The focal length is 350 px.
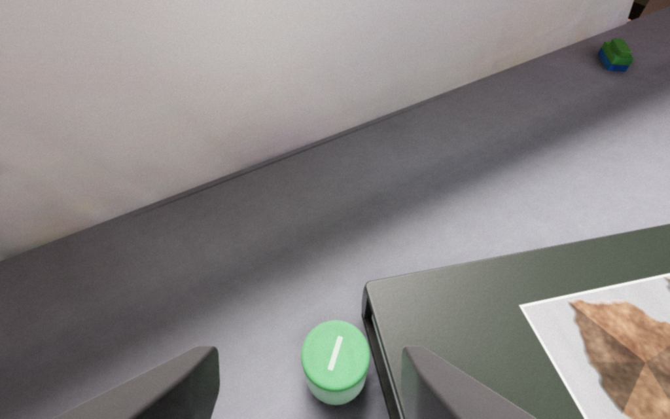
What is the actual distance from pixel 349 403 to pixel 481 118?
0.234 meters

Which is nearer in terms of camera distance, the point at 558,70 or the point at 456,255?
the point at 456,255

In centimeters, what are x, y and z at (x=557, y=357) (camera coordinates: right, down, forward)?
(8.7, 5.8, 13.8)

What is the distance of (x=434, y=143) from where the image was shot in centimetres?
26.8

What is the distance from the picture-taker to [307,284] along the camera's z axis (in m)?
0.196

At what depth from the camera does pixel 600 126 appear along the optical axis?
0.280m

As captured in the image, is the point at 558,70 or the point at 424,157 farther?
the point at 558,70

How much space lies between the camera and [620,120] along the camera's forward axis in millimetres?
284

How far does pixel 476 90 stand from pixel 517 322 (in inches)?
9.02

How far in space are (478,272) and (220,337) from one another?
0.424 feet

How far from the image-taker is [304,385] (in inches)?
6.44

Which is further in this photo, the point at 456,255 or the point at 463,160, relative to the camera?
the point at 463,160

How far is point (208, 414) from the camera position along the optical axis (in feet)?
0.223

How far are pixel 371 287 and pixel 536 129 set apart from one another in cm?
21.0

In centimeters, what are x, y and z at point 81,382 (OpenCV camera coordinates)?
(-11.8, 8.1, 16.5)

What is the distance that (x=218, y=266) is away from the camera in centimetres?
20.3

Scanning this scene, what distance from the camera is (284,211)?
22.8 cm

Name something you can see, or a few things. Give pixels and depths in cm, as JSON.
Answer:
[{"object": "green cylinder", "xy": [343, 355], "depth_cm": 14.5}]
